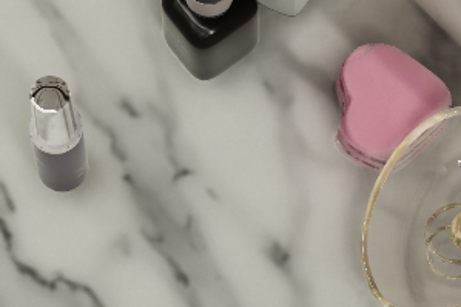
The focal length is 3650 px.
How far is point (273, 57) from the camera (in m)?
1.420
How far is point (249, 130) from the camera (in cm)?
141.0
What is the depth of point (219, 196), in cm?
140.1
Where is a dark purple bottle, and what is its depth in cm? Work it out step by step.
Location: (70, 164)
Endpoints: (34, 155), (86, 147)
Apparent size = √((86 - 34)² + (155 - 147)²) = 53 px
Real size ≈ 2.0 cm
Depth = focal length · real size / apparent size = 3650 · 2.0 / 53 = 137.7 cm
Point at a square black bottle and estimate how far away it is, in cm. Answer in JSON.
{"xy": [205, 37], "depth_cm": 138.0}
